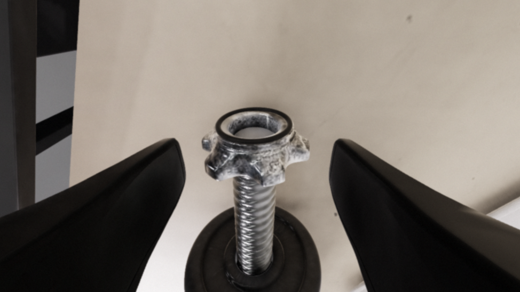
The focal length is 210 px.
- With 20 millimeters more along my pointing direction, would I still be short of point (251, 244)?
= No.
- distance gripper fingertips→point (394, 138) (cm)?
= 12.3
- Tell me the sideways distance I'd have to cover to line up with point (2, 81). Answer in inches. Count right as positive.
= -5.0
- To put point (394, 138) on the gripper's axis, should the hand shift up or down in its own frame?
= down
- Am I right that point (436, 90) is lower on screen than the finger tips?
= No.
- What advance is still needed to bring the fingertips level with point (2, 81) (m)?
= 0.028
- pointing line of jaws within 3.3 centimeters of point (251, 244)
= No.
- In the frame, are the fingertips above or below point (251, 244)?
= Above.
